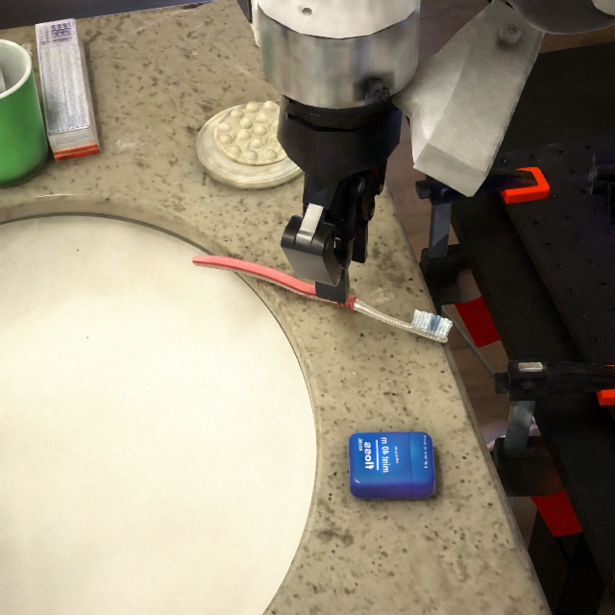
The long white box @ (59, 76) vs pixel (405, 364): is the first one farther from the camera?
Options: No | Yes
Yes
Who is nearer to the camera, pixel (227, 491) or the blue floss box @ (399, 459)?
Options: pixel (227, 491) | the blue floss box @ (399, 459)
the blue floss box @ (399, 459)
For this image, is the camera closer to pixel (458, 2) or not, when compared with the toothbrush @ (430, 328)?
Options: Yes | No
No
Using depth, how far is the long white box @ (59, 76) from the toothbrush @ (430, 328)?
Options: 23.4 in | 14.8 in
14.8 in
Okay, pixel (601, 259) versus pixel (455, 9): which one's closer to the camera?
Options: pixel (455, 9) | pixel (601, 259)
pixel (601, 259)
Looking at this photo, what's the depth of pixel (103, 423)?
Options: 3.6 in | 16.6 in | 35.8 in | 7.7 in
35.8 in
